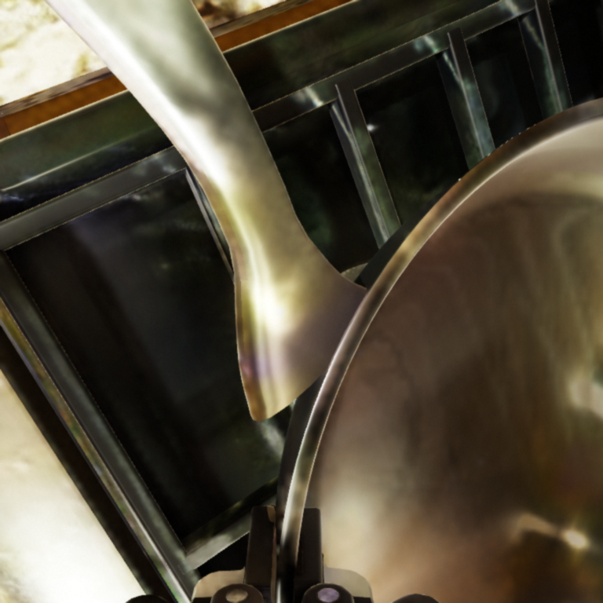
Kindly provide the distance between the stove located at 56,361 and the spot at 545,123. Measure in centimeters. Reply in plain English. The distance of the stove located at 56,361 from the spot at 545,123 is about 16.3 centimetres.
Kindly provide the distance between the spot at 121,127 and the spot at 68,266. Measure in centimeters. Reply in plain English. The distance of the spot at 121,127 from the spot at 68,266 is about 6.0 centimetres.
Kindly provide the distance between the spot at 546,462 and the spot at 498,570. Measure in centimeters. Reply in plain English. The distance of the spot at 546,462 from the spot at 498,570 is about 5.0 centimetres.
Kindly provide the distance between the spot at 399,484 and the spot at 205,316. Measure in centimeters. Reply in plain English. The distance of the spot at 399,484 from the spot at 205,316 is about 11.0 centimetres.
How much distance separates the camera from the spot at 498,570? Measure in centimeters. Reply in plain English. In camera coordinates, the spot at 498,570 has a depth of 25.1 centimetres.
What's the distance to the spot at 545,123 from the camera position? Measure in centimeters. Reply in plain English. Looking through the camera, the spot at 545,123 is about 15.7 centimetres away.
